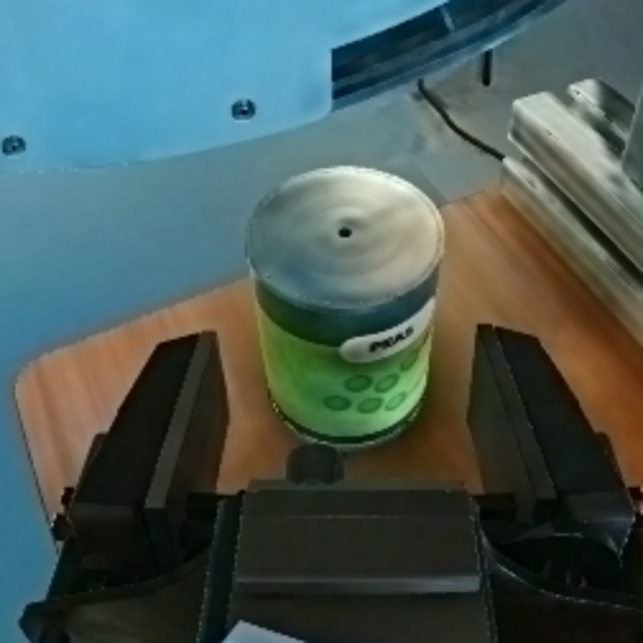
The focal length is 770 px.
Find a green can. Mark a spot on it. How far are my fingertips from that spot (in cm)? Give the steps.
Where the fingertips would meet: at (351, 373), depth ≈ 15.9 cm
Green can: at (355, 312), depth ≈ 15.2 cm
Ahead = object depth − fingertip depth = 15.2 − 15.9 = -0.7 cm
Right of the fingertips ≈ 0.1 cm
Down from the fingertips ≈ -1.3 cm
Distance = √(ahead² + right² + down²) = √((-0.7)² + 0.1² + (-1.3)²) = 1.5 cm
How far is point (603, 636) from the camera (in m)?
0.10
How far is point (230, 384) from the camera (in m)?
0.21
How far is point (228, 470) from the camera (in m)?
0.19
